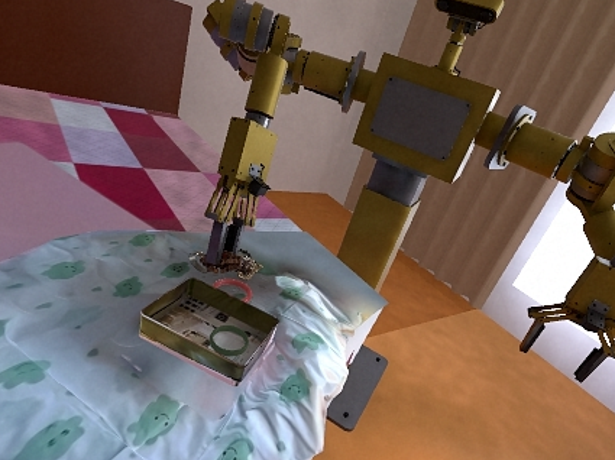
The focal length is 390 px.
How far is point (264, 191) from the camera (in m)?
0.64
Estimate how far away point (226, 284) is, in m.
0.85
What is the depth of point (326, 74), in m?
1.12
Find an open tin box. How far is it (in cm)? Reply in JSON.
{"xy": [203, 360], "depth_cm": 63.6}
